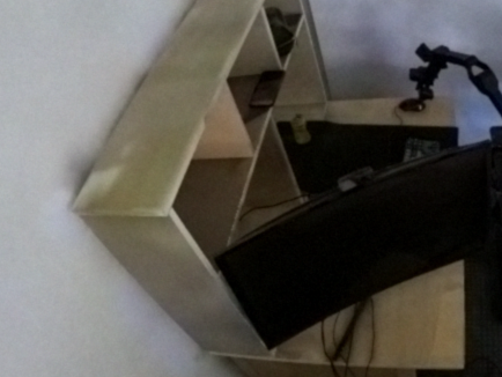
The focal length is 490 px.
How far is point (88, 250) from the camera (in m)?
1.053
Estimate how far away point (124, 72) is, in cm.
119.9
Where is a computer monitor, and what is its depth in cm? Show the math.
Position in the image: (310, 251)
Opposite edges: (244, 311), (491, 168)
Size in pixels = √((491 − 244)² + (311 − 168)²) = 285 px
Physical size ≈ 73.3 cm
Distance = focal length × physical size ÷ size in pixels = 490 × 73.3 ÷ 285 = 126.0 cm
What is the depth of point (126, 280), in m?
1.194
